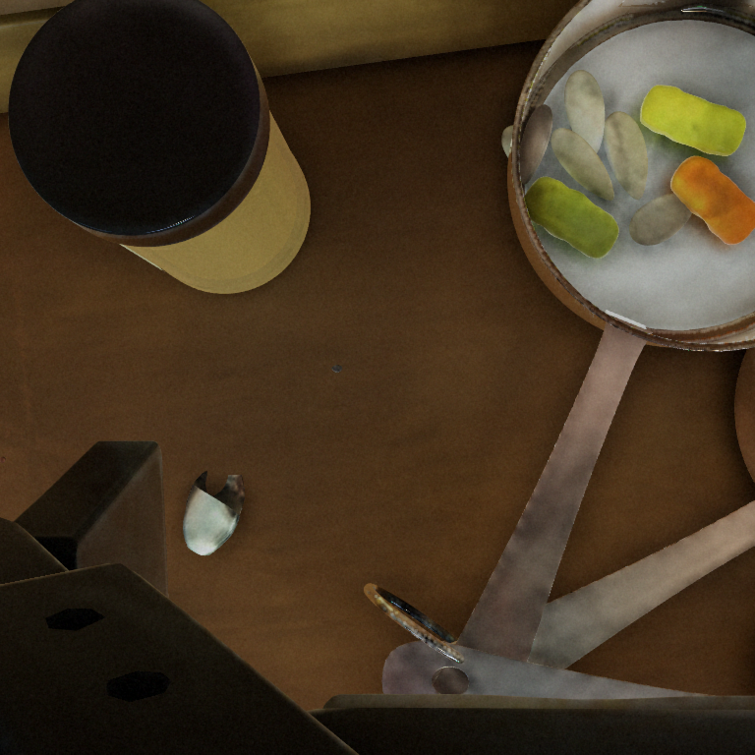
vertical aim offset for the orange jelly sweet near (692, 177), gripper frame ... 4 centimetres up
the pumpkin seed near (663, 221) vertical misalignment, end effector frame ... 3 centimetres up
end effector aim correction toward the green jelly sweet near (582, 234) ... 3 centimetres to the right; 2 centimetres up
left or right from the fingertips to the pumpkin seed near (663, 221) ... Right
